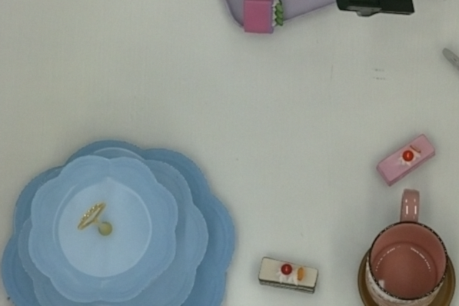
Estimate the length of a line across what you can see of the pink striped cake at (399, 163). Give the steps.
True size ≈ 6.9 cm
Endpoints: (381, 176), (430, 142)
Size in pixels = √((430 − 381)² + (176 − 142)²) = 60 px
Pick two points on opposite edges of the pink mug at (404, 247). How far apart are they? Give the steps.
True size ≈ 8.3 cm
Endpoints: (370, 247), (445, 247)
Size in pixels = 445 − 370 = 75 px
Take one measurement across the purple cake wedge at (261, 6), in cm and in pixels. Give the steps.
True size ≈ 4.5 cm
Endpoints: (243, 6), (281, 6)
Size in pixels = 281 − 243 = 38 px
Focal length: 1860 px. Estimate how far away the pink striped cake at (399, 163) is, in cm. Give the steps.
Distance from the camera = focal length × true size / size in pixels = 1860 × 6.9 / 60 = 213.9 cm
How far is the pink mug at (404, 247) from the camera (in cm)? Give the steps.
Distance from the camera = focal length × true size / size in pixels = 1860 × 8.3 / 75 = 205.8 cm
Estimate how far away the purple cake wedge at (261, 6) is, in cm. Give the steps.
Distance from the camera = focal length × true size / size in pixels = 1860 × 4.5 / 38 = 220.3 cm
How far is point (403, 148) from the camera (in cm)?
216.7
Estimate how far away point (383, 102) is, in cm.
221.6
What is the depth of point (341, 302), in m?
2.145
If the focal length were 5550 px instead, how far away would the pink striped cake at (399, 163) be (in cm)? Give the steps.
Distance from the camera = focal length × true size / size in pixels = 5550 × 6.9 / 60 = 638.2 cm
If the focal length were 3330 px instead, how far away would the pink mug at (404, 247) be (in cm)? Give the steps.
Distance from the camera = focal length × true size / size in pixels = 3330 × 8.3 / 75 = 368.5 cm
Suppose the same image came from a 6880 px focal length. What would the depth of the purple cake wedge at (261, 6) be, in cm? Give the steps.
Distance from the camera = focal length × true size / size in pixels = 6880 × 4.5 / 38 = 814.7 cm
